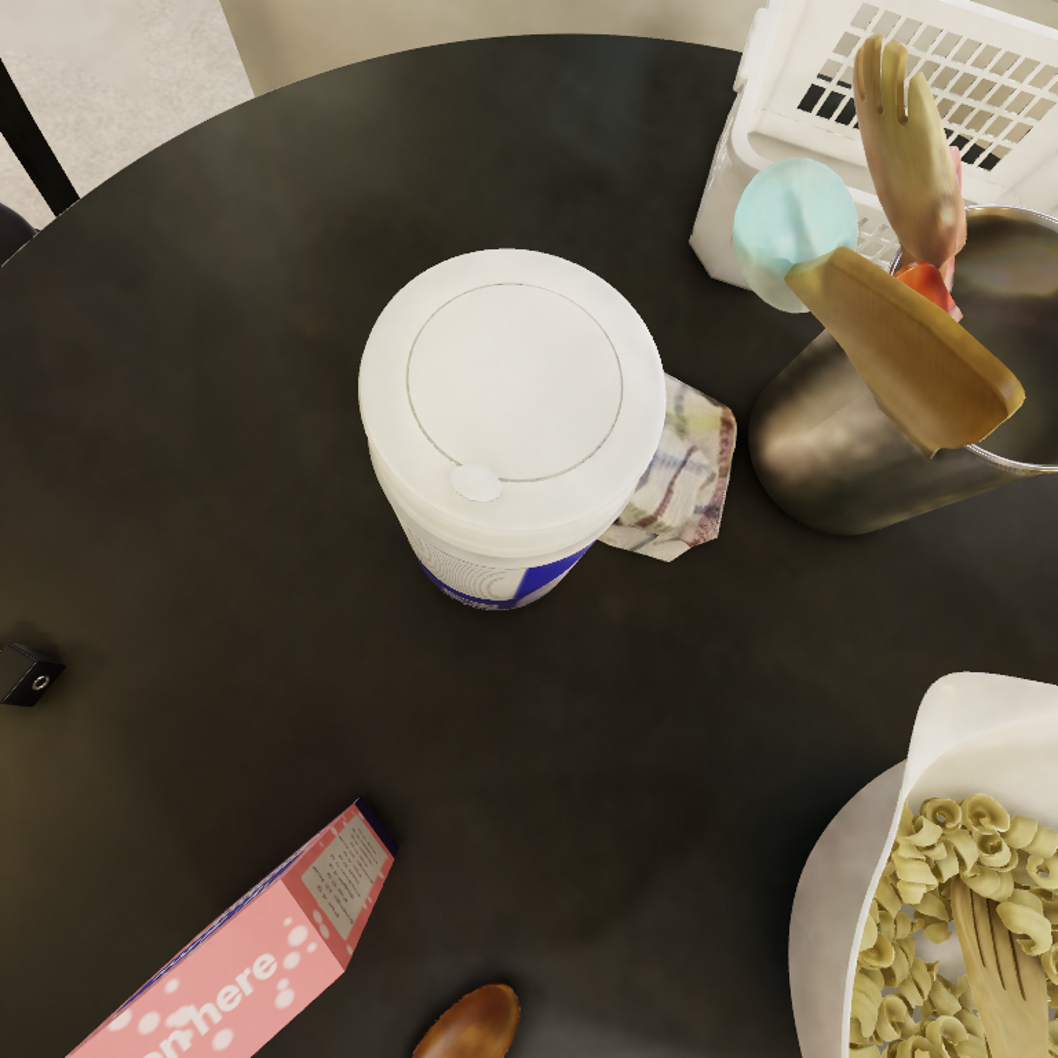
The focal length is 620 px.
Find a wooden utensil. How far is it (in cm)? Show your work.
Position in the image: (847, 299)
Opposite edges: (813, 259), (989, 434)
Apparent size = √((989 - 813)² + (434 - 259)²) = 248 px
Actual size ≈ 8.1 cm
Distance from the camera = focal length · actual size / apparent size = 620 · 8.1 / 248 = 20.2 cm
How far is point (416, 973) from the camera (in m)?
0.345
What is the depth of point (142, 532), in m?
0.388
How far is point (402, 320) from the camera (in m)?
0.208
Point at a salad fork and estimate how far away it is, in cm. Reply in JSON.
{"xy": [897, 172], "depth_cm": 24.8}
